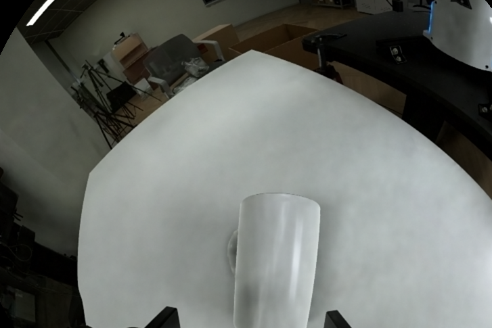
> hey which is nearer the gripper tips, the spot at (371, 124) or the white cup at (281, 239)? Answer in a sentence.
The white cup at (281, 239) is the nearer one.
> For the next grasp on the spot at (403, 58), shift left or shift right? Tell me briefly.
Right, I think.
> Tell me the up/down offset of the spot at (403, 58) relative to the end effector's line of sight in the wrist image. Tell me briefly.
Around 32.5 cm up, I think.
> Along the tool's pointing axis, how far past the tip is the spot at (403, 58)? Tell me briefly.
10.2 cm from the fingertips.
